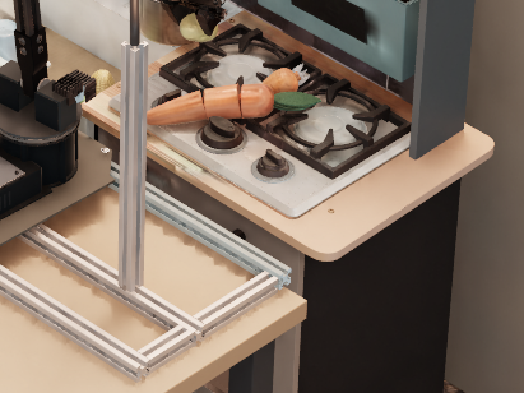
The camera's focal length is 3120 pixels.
the large orange carrot located at (217, 97)–the yellow oval food located at (193, 32) distance - 0.3 ft.
the yellow oval food camera range - 11.7 ft.
distance camera to the large orange carrot located at (217, 97) - 11.5 ft.
the knob located at (231, 132) depth value - 11.4 ft.
